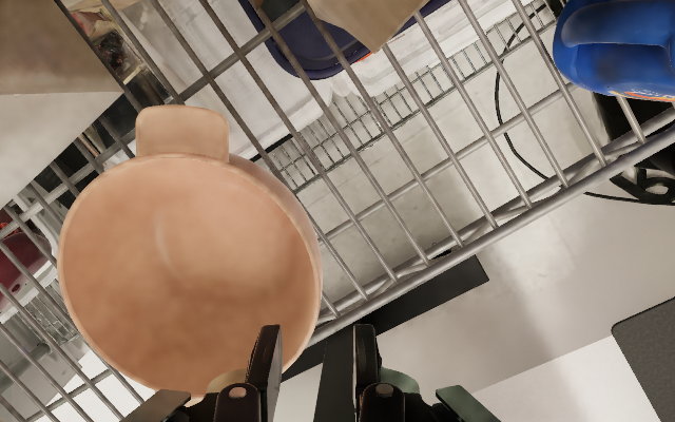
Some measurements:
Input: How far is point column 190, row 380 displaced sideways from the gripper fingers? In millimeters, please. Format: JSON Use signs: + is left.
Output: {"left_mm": 66}
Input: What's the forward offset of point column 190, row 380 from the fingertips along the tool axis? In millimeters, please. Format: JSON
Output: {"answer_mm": 43}
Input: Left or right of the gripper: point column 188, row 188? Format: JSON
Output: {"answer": "left"}
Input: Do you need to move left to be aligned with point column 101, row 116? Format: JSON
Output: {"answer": true}
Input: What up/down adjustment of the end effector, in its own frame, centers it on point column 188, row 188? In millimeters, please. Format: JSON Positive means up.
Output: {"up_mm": 43}
